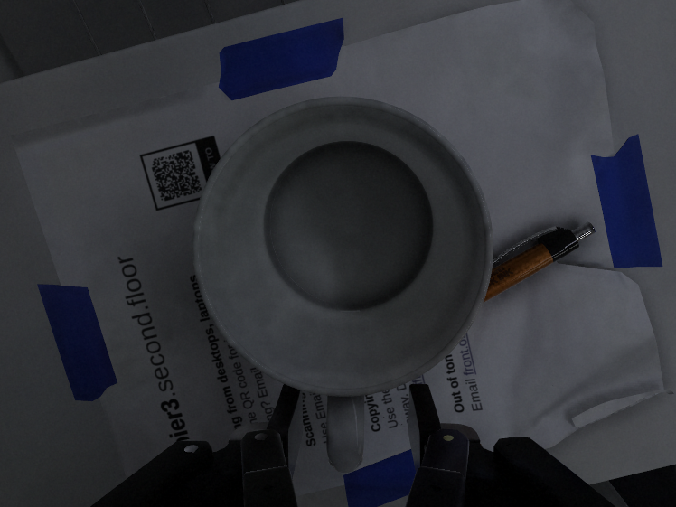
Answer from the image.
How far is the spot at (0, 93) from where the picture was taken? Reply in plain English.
Looks like 247mm.
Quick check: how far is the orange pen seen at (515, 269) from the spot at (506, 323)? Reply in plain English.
Close to 31mm.
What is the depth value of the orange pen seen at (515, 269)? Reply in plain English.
Around 235mm.
